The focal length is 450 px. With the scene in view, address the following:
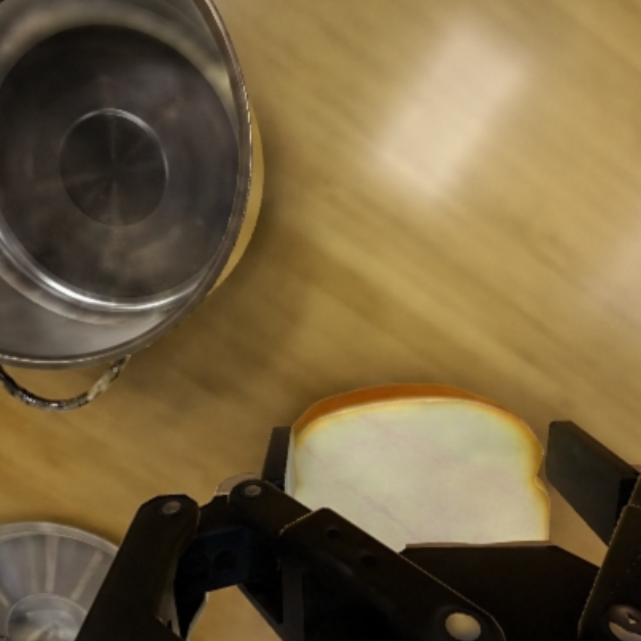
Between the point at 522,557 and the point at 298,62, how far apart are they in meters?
0.163

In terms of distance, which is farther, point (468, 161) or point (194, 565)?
point (468, 161)

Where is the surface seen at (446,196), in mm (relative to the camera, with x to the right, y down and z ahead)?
(46, -46, 172)

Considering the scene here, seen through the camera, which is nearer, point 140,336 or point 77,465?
point 140,336

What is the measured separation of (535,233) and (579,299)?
0.106ft

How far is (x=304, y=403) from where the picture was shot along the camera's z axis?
0.617ft

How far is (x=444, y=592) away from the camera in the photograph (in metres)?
0.070

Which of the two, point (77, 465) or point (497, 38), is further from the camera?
point (77, 465)

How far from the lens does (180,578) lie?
0.099 meters

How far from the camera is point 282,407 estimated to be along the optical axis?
0.189 metres

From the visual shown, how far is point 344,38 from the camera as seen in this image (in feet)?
0.531

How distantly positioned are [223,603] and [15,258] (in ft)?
0.586

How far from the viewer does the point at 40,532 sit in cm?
20.0

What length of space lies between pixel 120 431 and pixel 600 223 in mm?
209

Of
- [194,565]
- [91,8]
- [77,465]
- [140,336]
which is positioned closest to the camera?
[194,565]

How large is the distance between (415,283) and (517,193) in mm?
49

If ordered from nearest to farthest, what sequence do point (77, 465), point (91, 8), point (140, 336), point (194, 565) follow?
point (194, 565)
point (140, 336)
point (91, 8)
point (77, 465)

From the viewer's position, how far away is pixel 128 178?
17.0cm

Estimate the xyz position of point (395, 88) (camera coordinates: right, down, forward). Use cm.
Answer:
(2.6, -8.1, 16.5)

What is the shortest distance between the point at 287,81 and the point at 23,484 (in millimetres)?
202

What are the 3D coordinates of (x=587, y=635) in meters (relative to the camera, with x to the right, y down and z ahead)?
(0.038, 0.045, 0.063)

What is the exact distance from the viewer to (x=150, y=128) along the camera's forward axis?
16.7 centimetres

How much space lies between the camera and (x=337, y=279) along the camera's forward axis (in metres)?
0.178
